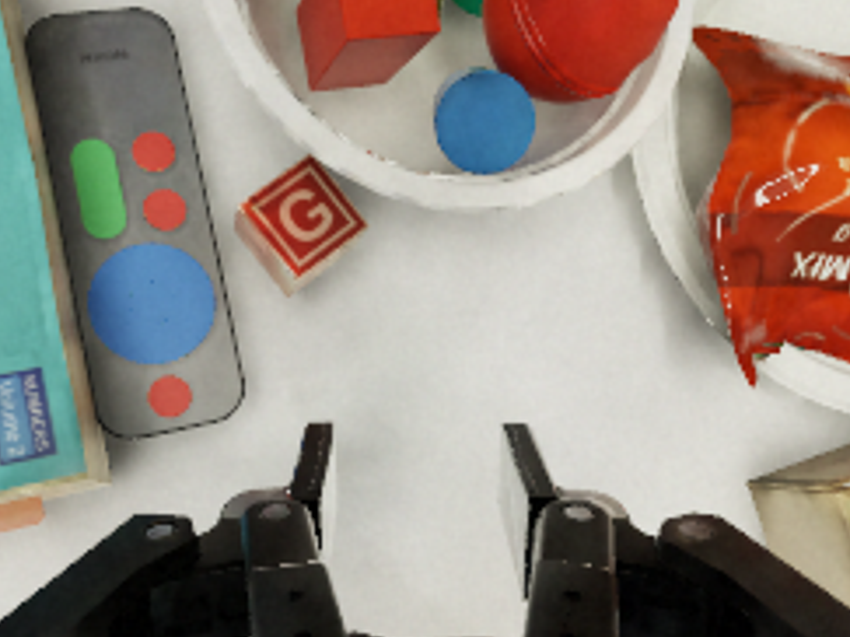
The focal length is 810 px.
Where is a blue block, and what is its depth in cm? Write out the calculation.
Pixel: (470, 106)
Endpoints: (484, 67), (484, 174)
Apparent span = 174 - 67 = 107 px
Physical span ≈ 3.0 cm
Depth = focal length · physical span / apparent span = 810 · 3.0 / 107 = 22.7 cm
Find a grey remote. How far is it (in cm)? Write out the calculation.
Pixel: (131, 152)
Endpoints: (92, 11), (176, 429)
Apparent span = √((176 - 92)² + (429 - 11)²) = 426 px
Physical span ≈ 13.9 cm
Depth = focal length · physical span / apparent span = 810 · 13.9 / 426 = 26.4 cm
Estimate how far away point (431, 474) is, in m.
0.283
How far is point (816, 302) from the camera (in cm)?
29.8
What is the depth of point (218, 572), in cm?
13.1
